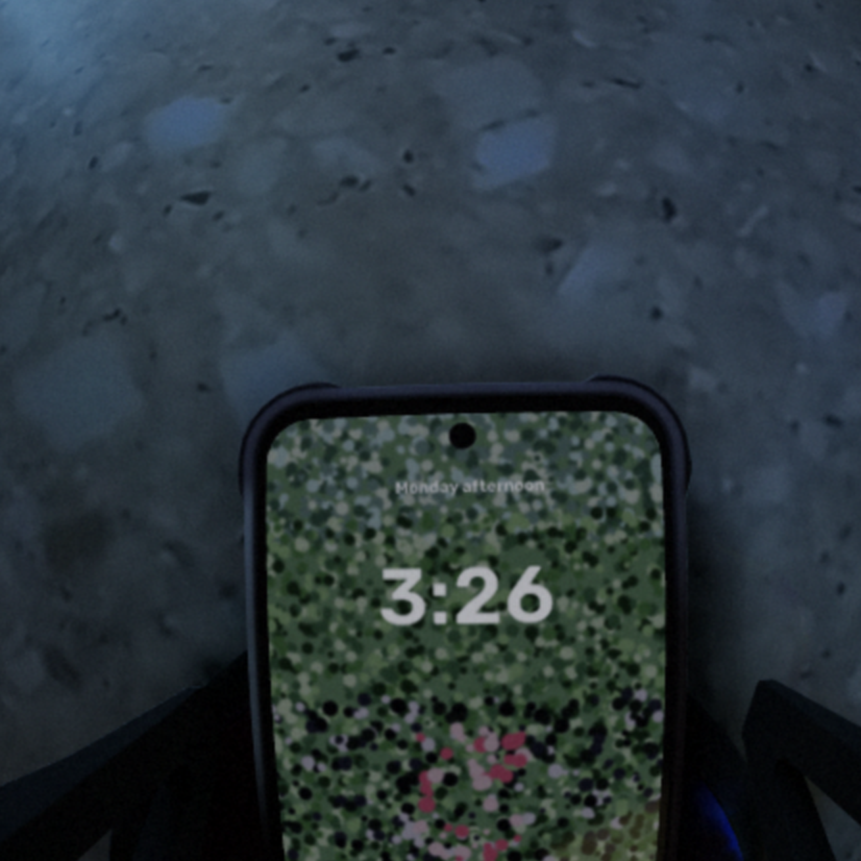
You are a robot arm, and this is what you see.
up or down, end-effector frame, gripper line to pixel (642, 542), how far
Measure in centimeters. up by 2.7 cm
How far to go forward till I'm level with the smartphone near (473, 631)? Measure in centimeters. roughly 0.9 cm
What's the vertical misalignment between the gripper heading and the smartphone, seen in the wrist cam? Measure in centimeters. up by 1.3 cm
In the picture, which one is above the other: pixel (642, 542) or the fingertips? pixel (642, 542)
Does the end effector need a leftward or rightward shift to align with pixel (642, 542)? right
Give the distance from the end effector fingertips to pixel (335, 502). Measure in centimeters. roughly 4.6 cm
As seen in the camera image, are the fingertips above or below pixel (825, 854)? above
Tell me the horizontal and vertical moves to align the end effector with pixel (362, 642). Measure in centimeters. left by 2.1 cm / up by 1.1 cm
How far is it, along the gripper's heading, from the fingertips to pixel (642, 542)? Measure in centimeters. roughly 1.7 cm
